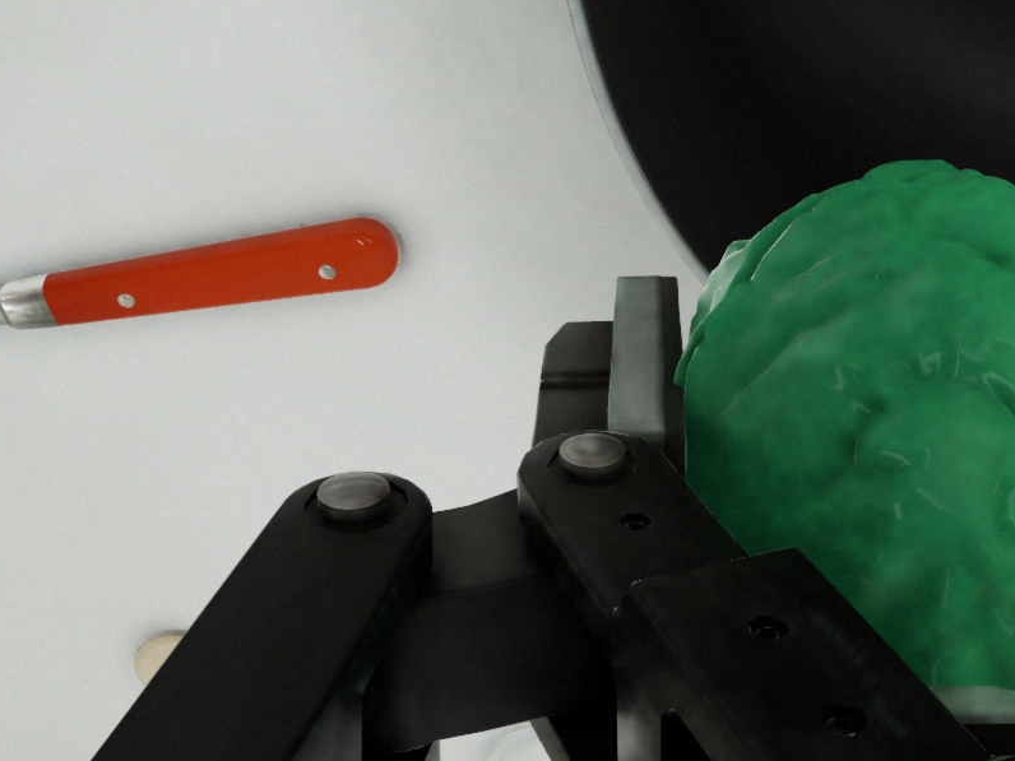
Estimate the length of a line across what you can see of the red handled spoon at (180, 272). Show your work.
Physical size ≈ 1.5 cm
Opposite edges: (178, 250), (185, 310)
Apparent size = √((185 - 178)² + (310 - 250)²) = 60 px
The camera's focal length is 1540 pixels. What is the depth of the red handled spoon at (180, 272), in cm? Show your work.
Distance from the camera = focal length · physical size / apparent size = 1540 · 1.5 / 60 = 38.5 cm
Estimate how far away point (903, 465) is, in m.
0.120
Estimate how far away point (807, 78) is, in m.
0.311
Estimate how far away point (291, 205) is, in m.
0.361
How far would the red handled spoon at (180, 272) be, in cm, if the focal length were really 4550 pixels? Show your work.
Distance from the camera = focal length · physical size / apparent size = 4550 · 1.5 / 60 = 113.8 cm
